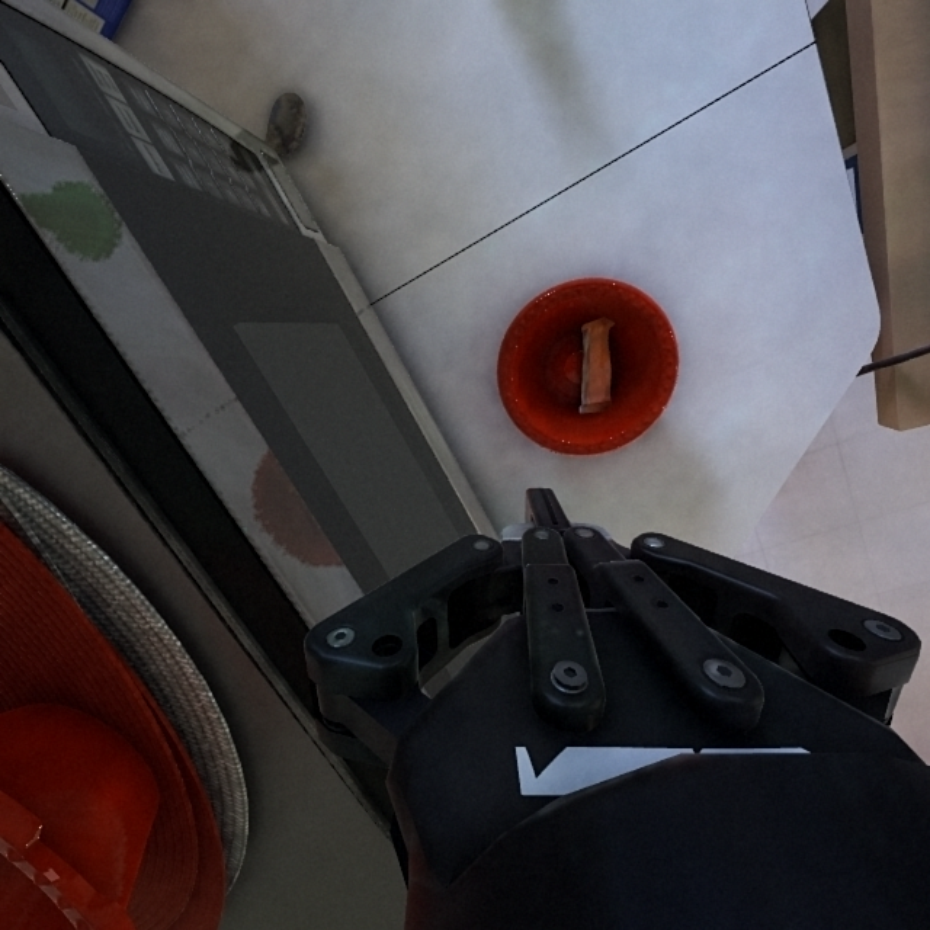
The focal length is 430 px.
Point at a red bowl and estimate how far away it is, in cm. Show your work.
Position in the image: (548, 329)
Opposite edges: (496, 366), (678, 366)
Size in the image = 678 - 496 = 182 px
True size ≈ 14.9 cm
Distance from the camera = focal length × true size / size in the image = 430 × 14.9 / 182 = 35.2 cm
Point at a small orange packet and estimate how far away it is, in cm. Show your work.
Position in the image: (593, 348)
Opposite edges: (596, 412), (598, 319)
Size in the image = √((598 - 596)² + (412 - 319)²) = 93 px
True size ≈ 8.3 cm
Distance from the camera = focal length × true size / size in the image = 430 × 8.3 / 93 = 38.4 cm
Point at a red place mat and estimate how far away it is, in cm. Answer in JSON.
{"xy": [212, 869], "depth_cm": 21.0}
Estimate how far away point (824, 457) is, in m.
1.072
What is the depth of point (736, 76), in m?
0.324
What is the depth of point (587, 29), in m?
0.330
